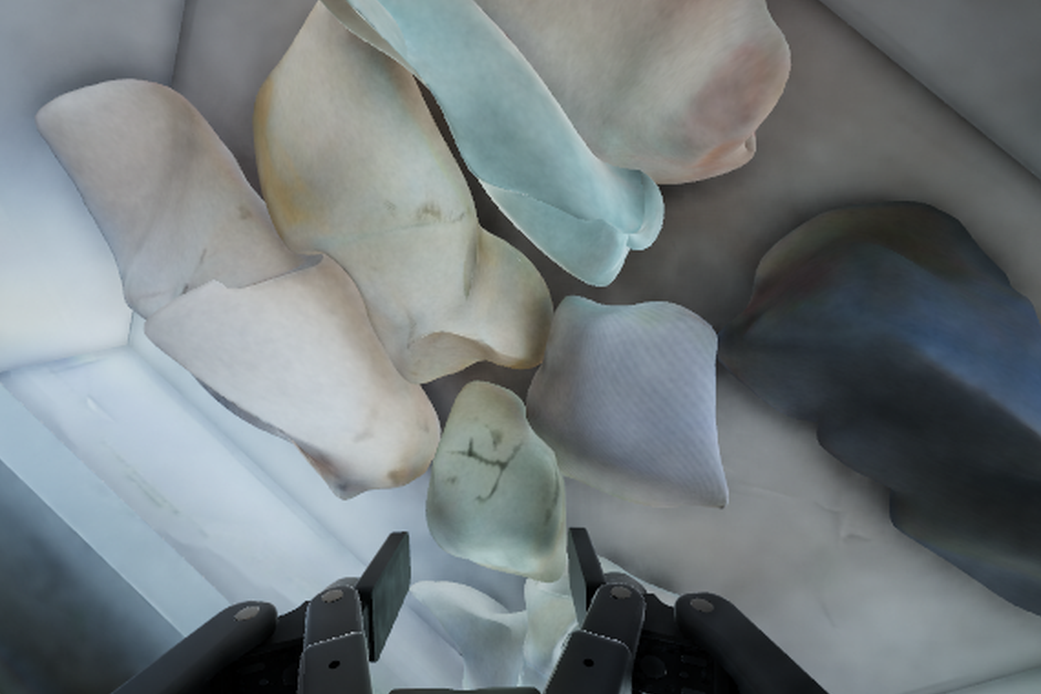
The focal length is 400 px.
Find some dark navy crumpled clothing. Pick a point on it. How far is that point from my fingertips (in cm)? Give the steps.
Where the fingertips would meet: pixel (489, 549), depth: about 15.4 cm
Dark navy crumpled clothing: pixel (1014, 472), depth: about 8.3 cm
Forward = object depth - fingertip depth = 8.3 - 15.4 = -7.1 cm
Right of the fingertips: about 11.2 cm
Down from the fingertips: about -4.6 cm
Straight-line distance = sqrt(forward^2 + right^2 + down^2) = sqrt((-7.1)^2 + 11.2^2 + (-4.6)^2) = 14.0 cm
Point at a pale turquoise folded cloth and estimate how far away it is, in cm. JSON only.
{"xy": [572, 183], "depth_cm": 9.4}
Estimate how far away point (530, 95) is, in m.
0.090
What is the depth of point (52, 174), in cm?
17.7
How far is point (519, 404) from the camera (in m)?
0.154
